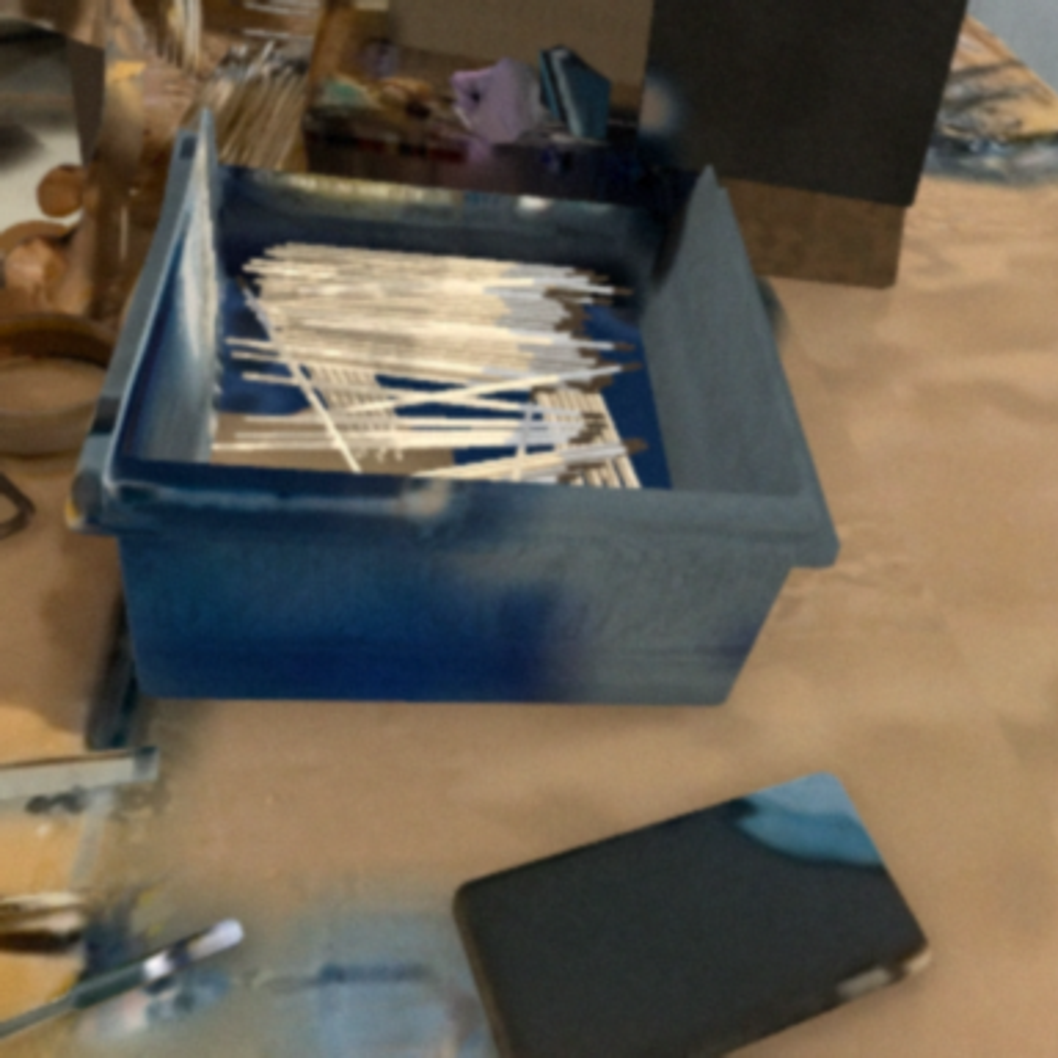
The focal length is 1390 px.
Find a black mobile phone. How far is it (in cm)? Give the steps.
Location: (582, 921)
Endpoints: (482, 1003), (892, 876)
Apparent span = sqrt((892 - 482)^2 + (1003 - 876)^2) = 429 px
Actual span: about 18.4 cm
Distance = focal length * actual span / apparent span = 1390 * 18.4 / 429 = 59.6 cm
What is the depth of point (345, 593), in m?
0.591
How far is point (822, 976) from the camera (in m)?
0.563
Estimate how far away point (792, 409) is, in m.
0.690
